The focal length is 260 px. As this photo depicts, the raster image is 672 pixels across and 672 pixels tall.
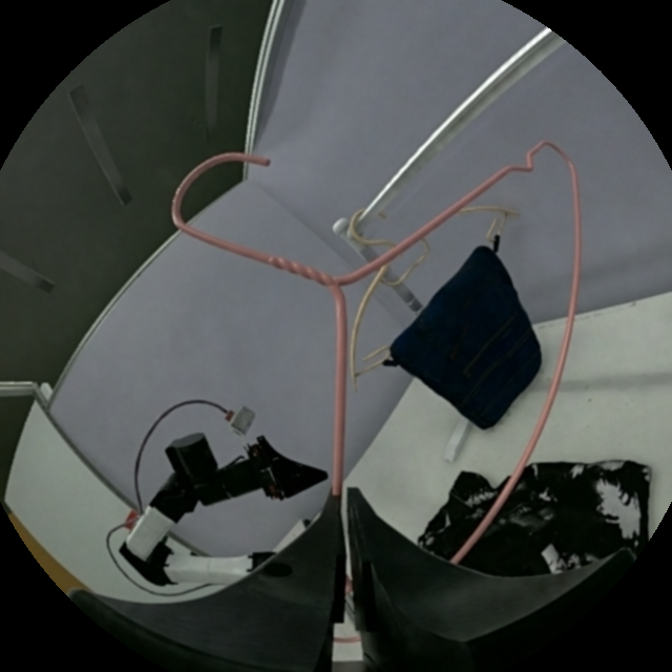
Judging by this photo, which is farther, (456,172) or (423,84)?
(456,172)

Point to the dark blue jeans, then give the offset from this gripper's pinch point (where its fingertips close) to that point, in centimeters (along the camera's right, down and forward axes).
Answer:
[489,326], offset (24.6, -8.7, 26.2)

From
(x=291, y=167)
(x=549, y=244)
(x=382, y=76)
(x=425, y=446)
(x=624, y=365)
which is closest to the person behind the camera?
(x=624, y=365)

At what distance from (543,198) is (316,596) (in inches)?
21.65

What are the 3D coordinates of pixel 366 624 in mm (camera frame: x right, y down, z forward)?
(6, 57, 27)

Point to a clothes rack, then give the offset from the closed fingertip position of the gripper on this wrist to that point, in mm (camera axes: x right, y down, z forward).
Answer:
(427, 149), offset (93, -265, 104)

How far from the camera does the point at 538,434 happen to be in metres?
0.094

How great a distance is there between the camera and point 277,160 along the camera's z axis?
24.59 inches

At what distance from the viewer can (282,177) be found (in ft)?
2.206

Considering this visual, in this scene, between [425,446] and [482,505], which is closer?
[482,505]

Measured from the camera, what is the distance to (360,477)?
0.646 meters

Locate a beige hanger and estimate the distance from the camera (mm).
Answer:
(352, 352), 414 mm

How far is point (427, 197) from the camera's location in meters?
0.488

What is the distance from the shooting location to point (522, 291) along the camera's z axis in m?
0.486

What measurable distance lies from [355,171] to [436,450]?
2.232ft

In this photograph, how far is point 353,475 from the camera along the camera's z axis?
0.680m

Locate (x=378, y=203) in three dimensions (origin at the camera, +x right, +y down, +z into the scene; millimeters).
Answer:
(58, -180, 315)

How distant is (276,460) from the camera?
35.1cm

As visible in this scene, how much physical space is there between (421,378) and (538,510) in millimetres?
286

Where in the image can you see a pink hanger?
(186, 229)

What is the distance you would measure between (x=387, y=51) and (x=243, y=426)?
0.699 metres
